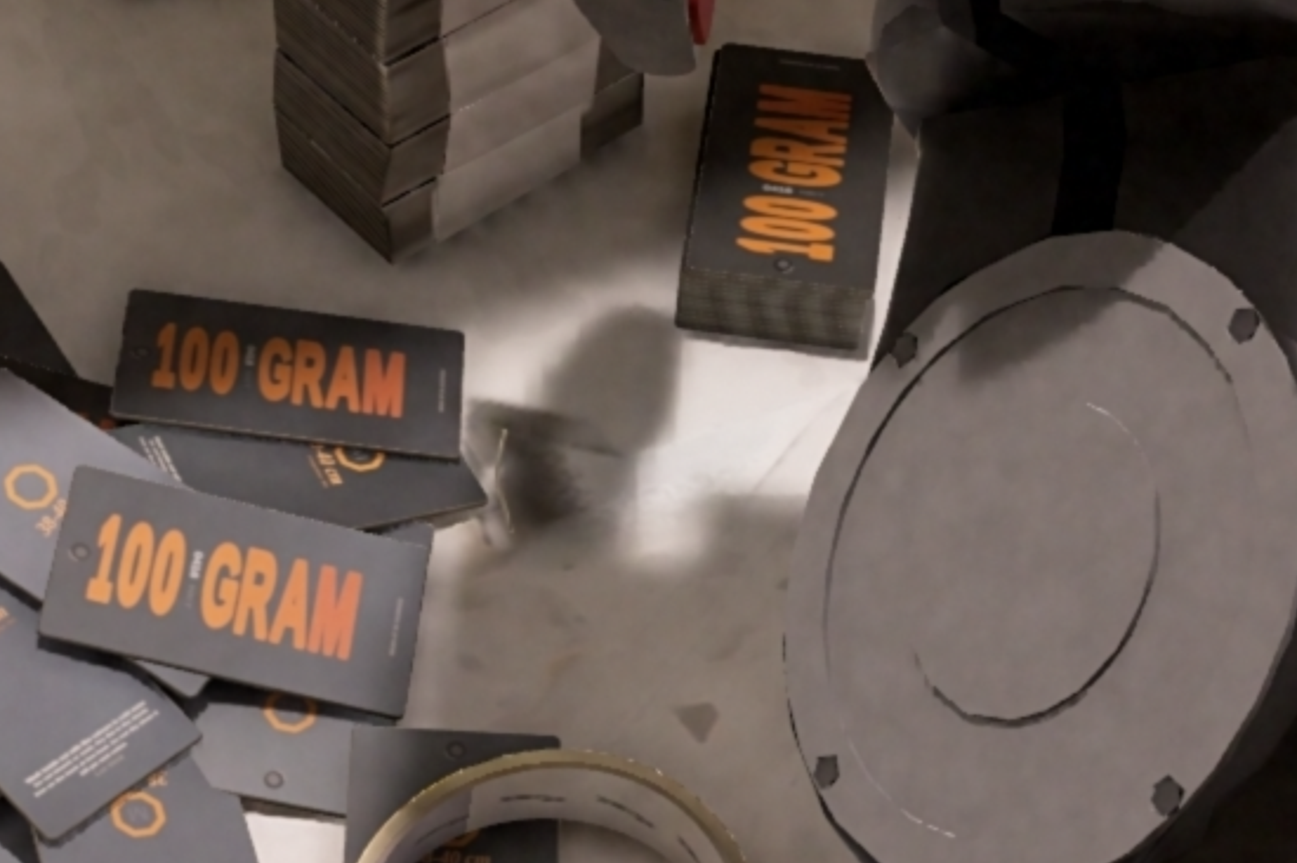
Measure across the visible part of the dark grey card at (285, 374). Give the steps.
Actual size ≈ 9.0 cm
Edges: (117, 352), (461, 397)
Size in pixels = √((461 − 117)² + (397 − 352)²) = 347 px
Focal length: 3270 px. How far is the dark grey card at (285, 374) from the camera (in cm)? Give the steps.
Depth = focal length × actual size ÷ size in pixels = 3270 × 9.0 ÷ 347 = 84.8 cm
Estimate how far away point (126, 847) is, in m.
0.749
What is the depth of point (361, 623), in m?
0.795
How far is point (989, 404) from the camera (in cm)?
34.1
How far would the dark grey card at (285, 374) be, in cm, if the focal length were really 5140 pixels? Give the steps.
Depth = focal length × actual size ÷ size in pixels = 5140 × 9.0 ÷ 347 = 133.3 cm
